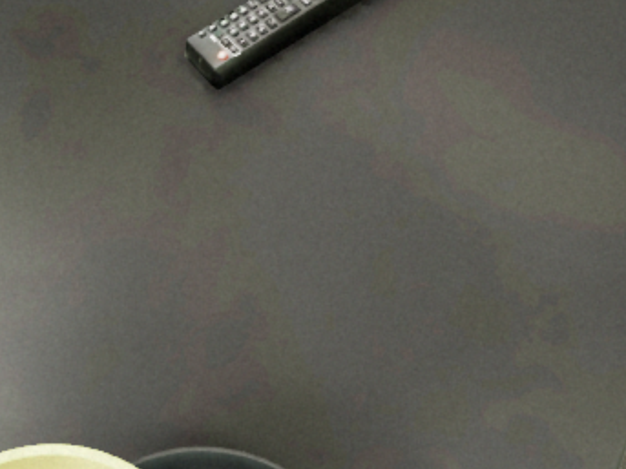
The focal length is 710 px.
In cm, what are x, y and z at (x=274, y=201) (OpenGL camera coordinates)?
(-2.7, 2.2, -48.1)

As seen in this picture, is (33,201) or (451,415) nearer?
(451,415)

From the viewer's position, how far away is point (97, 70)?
540mm

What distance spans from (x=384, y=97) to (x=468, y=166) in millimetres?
80

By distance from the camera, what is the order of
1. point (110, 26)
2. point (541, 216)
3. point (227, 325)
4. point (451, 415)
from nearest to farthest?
point (451, 415)
point (227, 325)
point (541, 216)
point (110, 26)

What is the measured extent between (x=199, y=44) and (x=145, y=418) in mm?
273

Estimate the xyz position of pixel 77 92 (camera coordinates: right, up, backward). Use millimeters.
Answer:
(-181, 110, -531)

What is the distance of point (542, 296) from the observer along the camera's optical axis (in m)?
0.446

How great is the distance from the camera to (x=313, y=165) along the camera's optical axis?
0.494m

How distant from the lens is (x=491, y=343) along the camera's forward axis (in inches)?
17.06

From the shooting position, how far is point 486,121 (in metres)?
0.507

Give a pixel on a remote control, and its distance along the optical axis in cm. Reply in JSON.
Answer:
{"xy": [247, 48], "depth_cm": 51.8}

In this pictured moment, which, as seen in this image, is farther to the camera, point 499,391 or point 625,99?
point 625,99

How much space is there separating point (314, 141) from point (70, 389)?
23.3 cm

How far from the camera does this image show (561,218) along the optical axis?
471 mm

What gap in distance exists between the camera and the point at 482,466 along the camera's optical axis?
1.318 feet

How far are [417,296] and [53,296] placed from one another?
233 mm

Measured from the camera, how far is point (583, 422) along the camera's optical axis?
1.352ft
